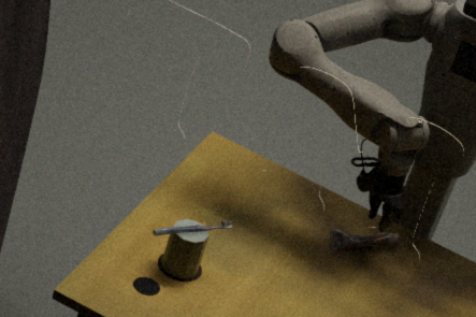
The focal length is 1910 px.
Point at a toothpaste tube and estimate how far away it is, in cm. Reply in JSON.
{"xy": [340, 242], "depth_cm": 443.7}
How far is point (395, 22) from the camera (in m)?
4.329
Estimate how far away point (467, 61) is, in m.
4.285
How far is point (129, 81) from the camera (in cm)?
612.3
